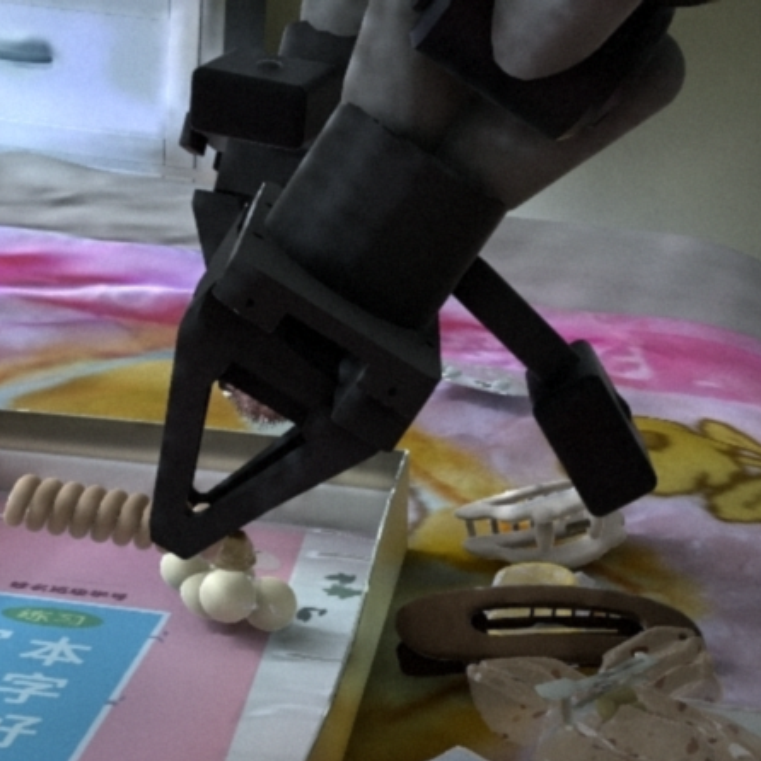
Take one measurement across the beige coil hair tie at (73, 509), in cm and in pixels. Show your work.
Actual size ≈ 4.2 cm
Edge pixels: (8, 499), (148, 522)
Size in pixels = √((148 - 8)² + (522 - 499)²) = 142 px
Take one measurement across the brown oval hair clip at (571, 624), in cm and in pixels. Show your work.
Actual size ≈ 10.8 cm
Edge pixels: (399, 635), (687, 617)
Size in pixels = √((687 - 399)² + (635 - 617)²) = 289 px
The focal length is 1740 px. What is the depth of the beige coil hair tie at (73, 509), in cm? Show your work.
Distance = focal length × actual size / size in pixels = 1740 × 4.2 / 142 = 51.5 cm
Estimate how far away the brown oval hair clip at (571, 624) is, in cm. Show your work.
Distance = focal length × actual size / size in pixels = 1740 × 10.8 / 289 = 65.0 cm
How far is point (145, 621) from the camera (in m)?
0.643
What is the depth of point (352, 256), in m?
0.481
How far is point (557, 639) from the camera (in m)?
0.606
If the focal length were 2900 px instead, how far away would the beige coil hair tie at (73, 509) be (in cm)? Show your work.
Distance = focal length × actual size / size in pixels = 2900 × 4.2 / 142 = 85.8 cm
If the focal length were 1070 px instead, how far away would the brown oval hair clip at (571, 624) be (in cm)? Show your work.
Distance = focal length × actual size / size in pixels = 1070 × 10.8 / 289 = 40.0 cm
